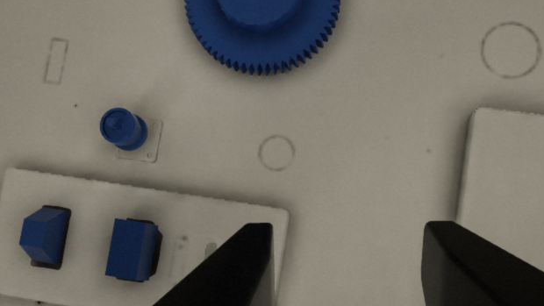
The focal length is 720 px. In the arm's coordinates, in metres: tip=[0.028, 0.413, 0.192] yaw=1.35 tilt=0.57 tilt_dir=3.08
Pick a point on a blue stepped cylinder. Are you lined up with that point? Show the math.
Blue stepped cylinder: at (124, 133)
Where the gripper would land: (356, 267)
Gap right in the picture ~ -0.085 m
Gap up in the picture ~ 0.051 m
Picture right, in the arm's axes = (cos(yaw), sin(yaw)) = (cos(1.35), sin(1.35)) = (0.219, 0.976)
Picture up, in the arm's axes = (-sin(yaw), cos(yaw)) = (-0.976, 0.219)
Move = gap right * picture right + gap up * picture up = -0.085 * (0.219, 0.976) + 0.051 * (-0.976, 0.219) = (-0.068, -0.072) m
New position = tip + move = (0.028, 0.413) + (-0.068, -0.072) = (-0.040, 0.341) m
Length of the move = sqrt((-0.068)**2 + (-0.072)**2) = 0.099 m
Lined up (within 0.02 m)? 0.099 >= 0.02, so no
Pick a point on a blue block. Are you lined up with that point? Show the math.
Blue block: at (34, 233)
Where the gripper would land: (356, 267)
Gap right in the picture ~ -0.119 m
Gap up in the picture ~ 0.013 m
Picture right, in the arm's axes = (cos(yaw), sin(yaw)) = (cos(1.35), sin(1.35)) = (0.219, 0.976)
Picture up, in the arm's axes = (-sin(yaw), cos(yaw)) = (-0.976, 0.219)
Move = gap right * picture right + gap up * picture up = -0.119 * (0.219, 0.976) + 0.013 * (-0.976, 0.219) = (-0.039, -0.113) m
New position = tip + move = (0.028, 0.413) + (-0.039, -0.113) = (-0.011, 0.300) m
Length of the move = sqrt((-0.039)**2 + (-0.113)**2) = 0.120 m
Lined up (within 0.02 m)? 0.120 >= 0.02, so no
